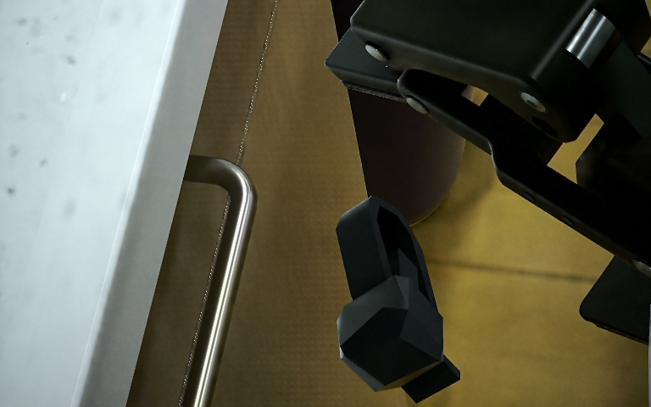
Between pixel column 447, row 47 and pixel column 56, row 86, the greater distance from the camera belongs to pixel column 56, row 86.
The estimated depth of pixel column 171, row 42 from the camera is 56.9 cm.
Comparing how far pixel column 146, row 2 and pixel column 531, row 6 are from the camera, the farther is pixel column 146, row 2.
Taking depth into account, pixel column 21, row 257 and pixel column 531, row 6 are 16.9 cm apart.
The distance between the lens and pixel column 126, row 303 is 55.3 cm.
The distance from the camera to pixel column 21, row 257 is 54.3 cm.
